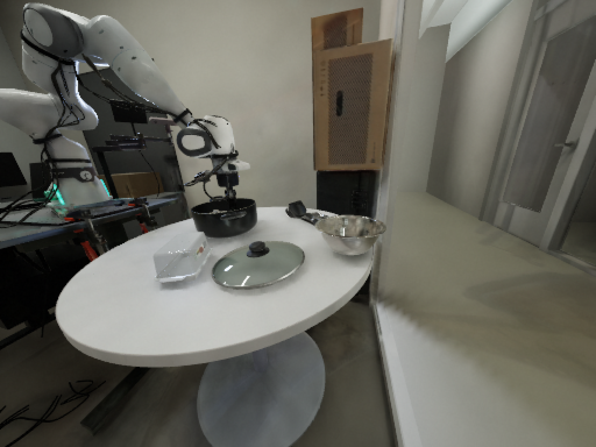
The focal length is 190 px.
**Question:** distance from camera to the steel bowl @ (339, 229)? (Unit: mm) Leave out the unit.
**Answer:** 656

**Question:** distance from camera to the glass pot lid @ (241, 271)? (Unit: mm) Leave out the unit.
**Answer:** 453

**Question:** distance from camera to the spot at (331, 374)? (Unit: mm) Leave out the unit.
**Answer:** 936

